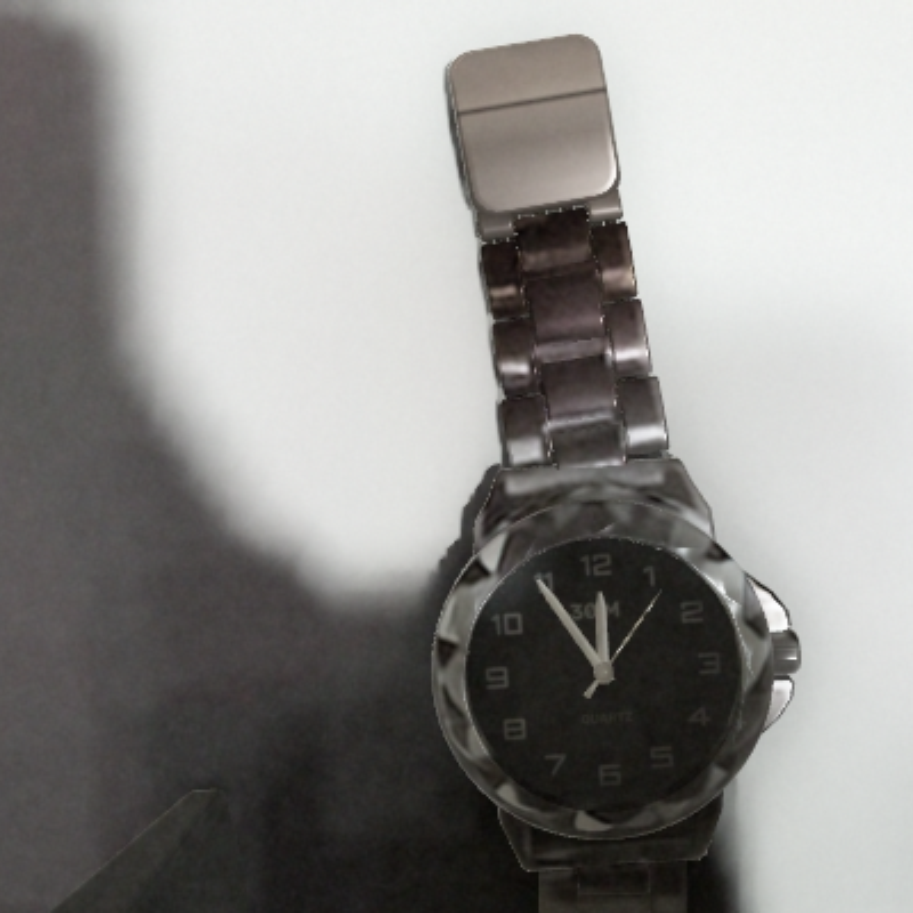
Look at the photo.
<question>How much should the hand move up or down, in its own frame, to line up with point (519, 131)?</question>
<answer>Up 5.0 centimeters</answer>
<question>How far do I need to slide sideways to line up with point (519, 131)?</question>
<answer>Left 0.6 centimeters</answer>
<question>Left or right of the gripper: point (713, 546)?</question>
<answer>Right</answer>
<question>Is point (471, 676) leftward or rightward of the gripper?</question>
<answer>Left</answer>
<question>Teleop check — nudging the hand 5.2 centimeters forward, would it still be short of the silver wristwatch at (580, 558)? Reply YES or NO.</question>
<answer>NO</answer>
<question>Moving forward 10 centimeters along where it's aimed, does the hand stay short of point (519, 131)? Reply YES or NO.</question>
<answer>NO</answer>
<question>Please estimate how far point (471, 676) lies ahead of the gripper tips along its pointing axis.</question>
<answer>3.4 centimeters</answer>
